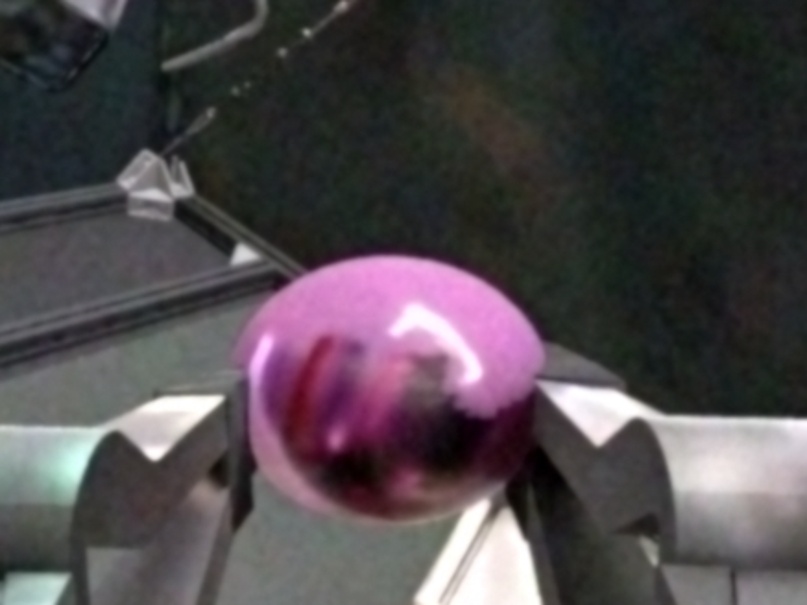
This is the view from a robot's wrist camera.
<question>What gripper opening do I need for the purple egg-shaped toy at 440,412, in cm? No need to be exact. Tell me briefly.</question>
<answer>To fit around the purple egg-shaped toy at 440,412, the fingers should spread 4 cm.</answer>
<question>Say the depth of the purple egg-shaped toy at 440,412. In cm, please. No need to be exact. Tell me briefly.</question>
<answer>From the lens, the purple egg-shaped toy at 440,412 is about 12 cm away.</answer>
